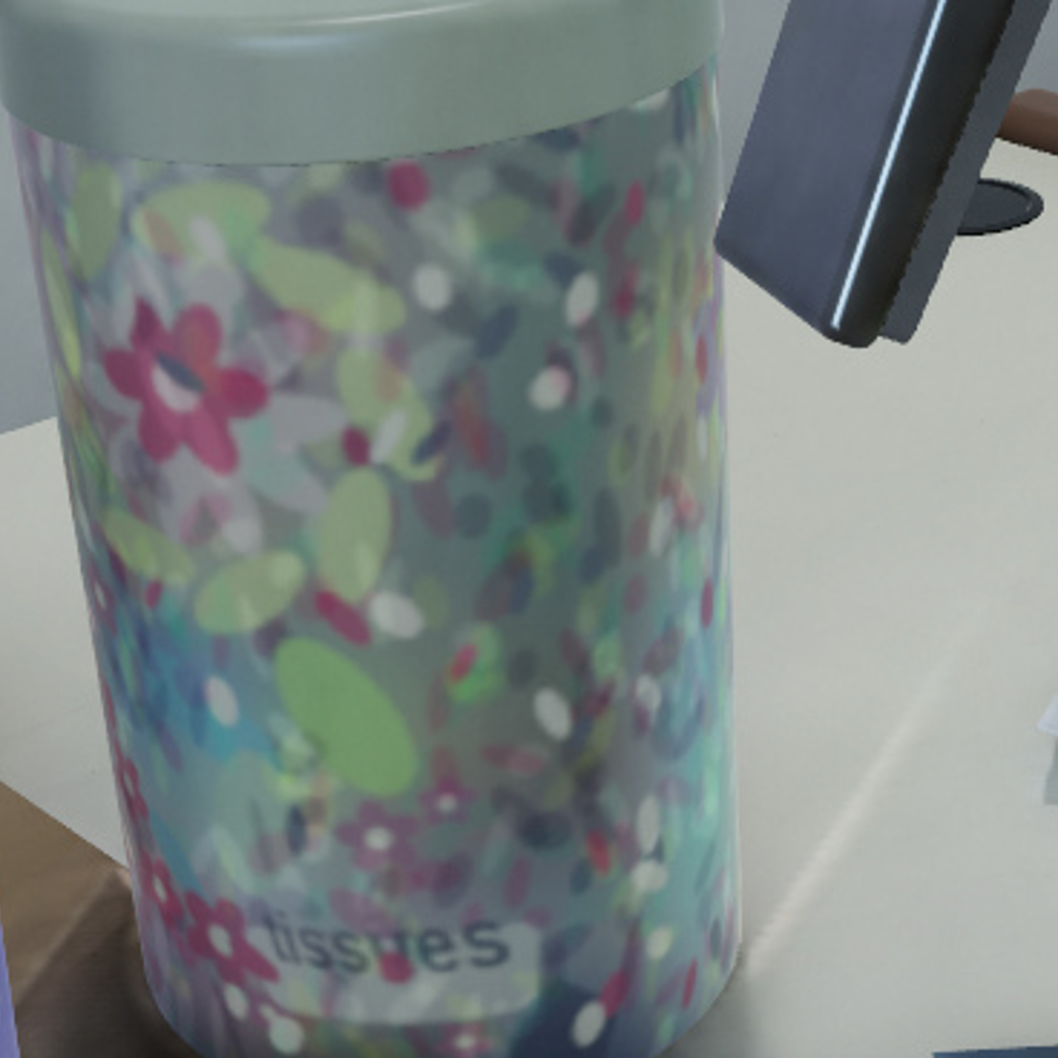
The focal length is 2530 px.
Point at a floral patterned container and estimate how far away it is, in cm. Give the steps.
Pixel: (363, 567)
Opposite edges: (89, 630), (732, 570)
Apparent size = sqrt((732 - 89)^2 + (630 - 570)^2) = 646 px
Real size: about 9.0 cm
Distance = focal length * real size / apparent size = 2530 * 9.0 / 646 = 35.2 cm
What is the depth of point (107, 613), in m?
0.351
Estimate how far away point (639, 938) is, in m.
0.361
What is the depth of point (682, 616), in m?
0.347
